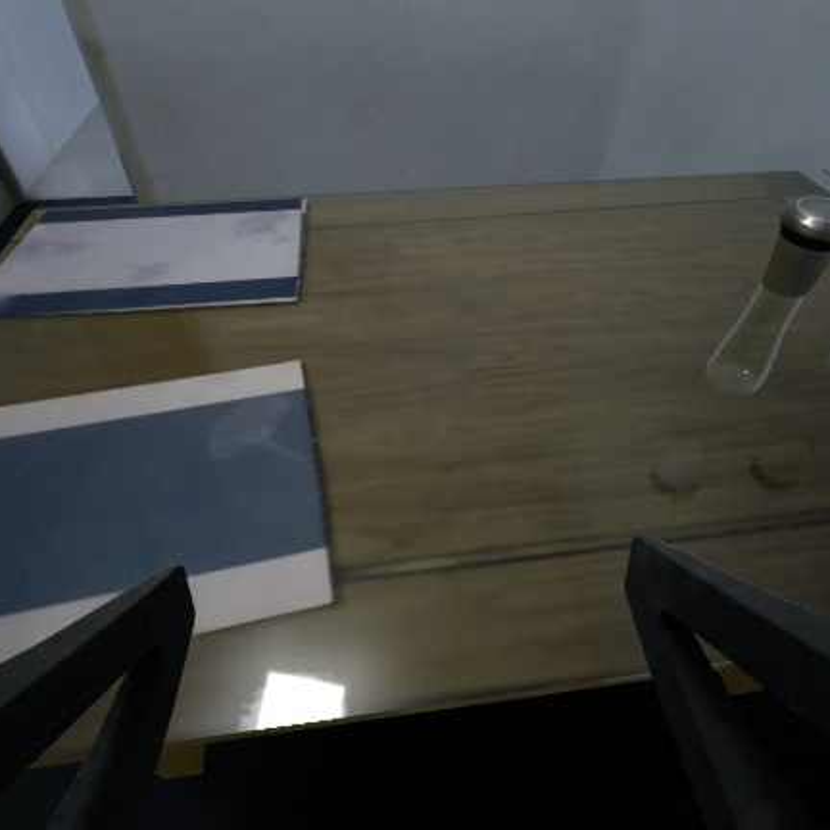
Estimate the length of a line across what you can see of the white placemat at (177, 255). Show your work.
Real size ~ 42.9 cm
Edges: (0, 266), (303, 248)
Size in pixels = sqrt((303 - 0)**2 + (266 - 248)**2) = 304 px
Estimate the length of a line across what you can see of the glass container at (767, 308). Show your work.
Real size ~ 17.7 cm
Edges: (717, 387), (812, 238)
Size in pixels = sqrt((812 - 717)**2 + (387 - 238)**2) = 177 px
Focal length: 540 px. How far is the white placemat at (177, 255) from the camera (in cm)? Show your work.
Distance = focal length * real size / size in pixels = 540 * 42.9 / 304 = 76.2 cm
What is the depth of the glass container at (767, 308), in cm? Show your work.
Distance = focal length * real size / size in pixels = 540 * 17.7 / 177 = 54.0 cm
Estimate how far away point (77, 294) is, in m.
0.729
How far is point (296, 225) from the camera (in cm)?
85.6
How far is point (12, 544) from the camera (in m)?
0.471
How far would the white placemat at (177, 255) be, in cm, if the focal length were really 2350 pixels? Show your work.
Distance = focal length * real size / size in pixels = 2350 * 42.9 / 304 = 331.6 cm
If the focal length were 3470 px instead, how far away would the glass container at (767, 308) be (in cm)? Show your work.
Distance = focal length * real size / size in pixels = 3470 * 17.7 / 177 = 347.0 cm
